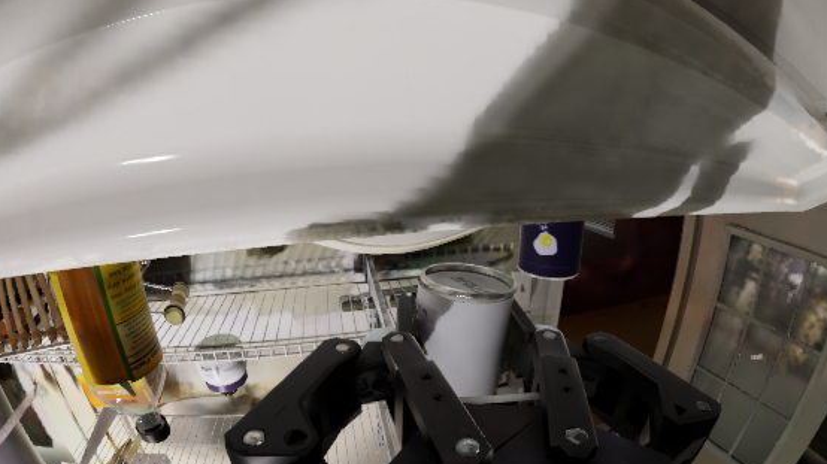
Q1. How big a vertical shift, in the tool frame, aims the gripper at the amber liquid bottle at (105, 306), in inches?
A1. 0.3 down

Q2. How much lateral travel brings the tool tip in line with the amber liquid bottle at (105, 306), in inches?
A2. 8.4 to the left

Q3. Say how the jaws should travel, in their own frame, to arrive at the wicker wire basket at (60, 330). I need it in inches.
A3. 13.2 to the left, 2.1 down, 1.8 forward

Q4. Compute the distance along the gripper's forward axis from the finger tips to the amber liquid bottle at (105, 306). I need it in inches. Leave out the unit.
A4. 0.4

